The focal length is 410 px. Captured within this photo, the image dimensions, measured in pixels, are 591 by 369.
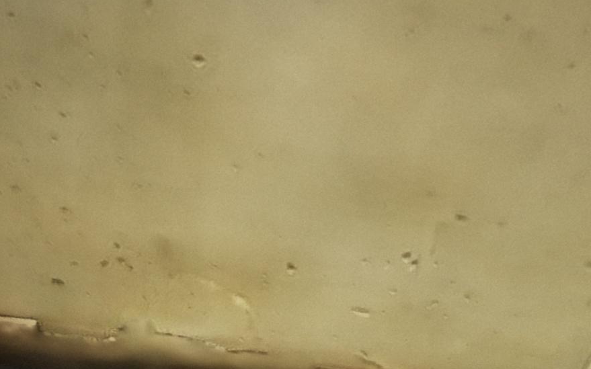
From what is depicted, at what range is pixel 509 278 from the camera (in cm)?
35.4

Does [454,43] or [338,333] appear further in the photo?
[338,333]

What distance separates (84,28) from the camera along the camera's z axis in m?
0.267

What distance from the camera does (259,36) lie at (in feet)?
0.883

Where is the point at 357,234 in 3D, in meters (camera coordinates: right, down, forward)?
(0.050, 0.041, 0.336)

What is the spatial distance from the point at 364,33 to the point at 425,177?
11.5 cm

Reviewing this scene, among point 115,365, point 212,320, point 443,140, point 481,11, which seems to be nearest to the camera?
point 481,11

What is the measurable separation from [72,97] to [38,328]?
23.8 cm

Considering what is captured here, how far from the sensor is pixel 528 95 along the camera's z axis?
28.6 cm

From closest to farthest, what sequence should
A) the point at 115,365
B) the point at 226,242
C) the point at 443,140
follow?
the point at 443,140
the point at 226,242
the point at 115,365

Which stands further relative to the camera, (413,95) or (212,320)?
(212,320)

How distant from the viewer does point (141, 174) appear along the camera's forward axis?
31.4 centimetres

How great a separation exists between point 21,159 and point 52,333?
0.597ft

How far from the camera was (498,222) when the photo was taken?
330 millimetres

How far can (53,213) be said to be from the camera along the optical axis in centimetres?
33.0

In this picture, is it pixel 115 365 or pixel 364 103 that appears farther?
pixel 115 365

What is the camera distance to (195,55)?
0.274m

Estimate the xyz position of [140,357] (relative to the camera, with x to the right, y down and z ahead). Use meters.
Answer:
(-0.152, 0.169, 0.400)

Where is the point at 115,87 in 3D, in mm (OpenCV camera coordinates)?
(-127, -68, 284)

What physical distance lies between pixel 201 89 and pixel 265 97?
4.5 centimetres

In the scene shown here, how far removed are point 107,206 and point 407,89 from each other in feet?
0.808

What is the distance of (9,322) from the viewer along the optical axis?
1.254ft

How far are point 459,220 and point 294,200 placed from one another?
13.0cm
